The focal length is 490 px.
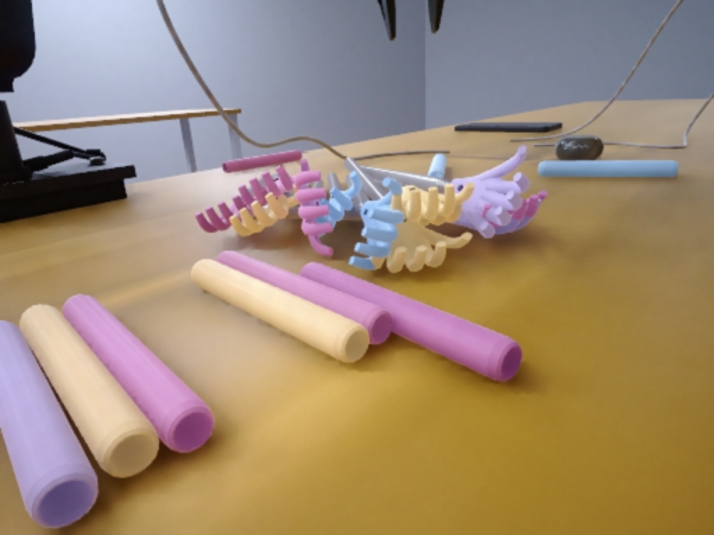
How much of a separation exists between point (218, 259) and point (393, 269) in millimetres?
80

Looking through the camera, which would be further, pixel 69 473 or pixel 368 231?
pixel 368 231

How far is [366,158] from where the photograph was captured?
57.5 cm

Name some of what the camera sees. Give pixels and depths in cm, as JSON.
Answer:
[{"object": "pink handle", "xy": [453, 330], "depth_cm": 14.7}, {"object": "lilac handle", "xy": [60, 488], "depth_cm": 10.9}, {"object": "smartphone", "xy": [536, 127], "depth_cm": 75.0}, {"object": "yellow handle", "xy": [212, 275], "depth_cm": 20.5}]

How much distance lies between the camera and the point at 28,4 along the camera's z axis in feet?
1.193

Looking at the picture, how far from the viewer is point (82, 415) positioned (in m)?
0.119

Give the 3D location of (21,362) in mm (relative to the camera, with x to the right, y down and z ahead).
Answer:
(-95, 27, 141)

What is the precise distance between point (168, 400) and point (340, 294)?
0.071 m

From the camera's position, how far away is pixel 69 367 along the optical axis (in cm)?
13.7

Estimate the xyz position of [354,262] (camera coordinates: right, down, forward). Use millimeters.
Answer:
(-1, -2, 218)

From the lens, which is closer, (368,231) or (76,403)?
(76,403)

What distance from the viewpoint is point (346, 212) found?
0.306 m

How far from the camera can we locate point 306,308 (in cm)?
16.5

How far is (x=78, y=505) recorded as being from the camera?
10.3cm

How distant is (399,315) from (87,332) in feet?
0.335

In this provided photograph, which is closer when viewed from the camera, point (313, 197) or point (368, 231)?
point (368, 231)

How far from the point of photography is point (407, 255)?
0.235m

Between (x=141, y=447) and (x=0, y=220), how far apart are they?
33.4 cm
